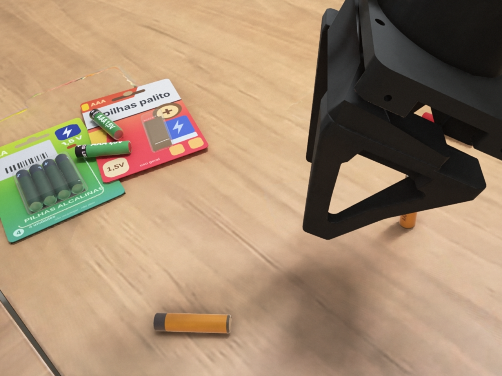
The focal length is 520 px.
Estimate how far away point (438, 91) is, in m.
0.162
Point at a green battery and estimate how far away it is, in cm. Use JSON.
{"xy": [104, 148], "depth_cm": 41.4}
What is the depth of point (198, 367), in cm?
28.4
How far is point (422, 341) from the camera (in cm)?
28.1
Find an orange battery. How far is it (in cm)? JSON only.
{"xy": [220, 326], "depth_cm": 29.0}
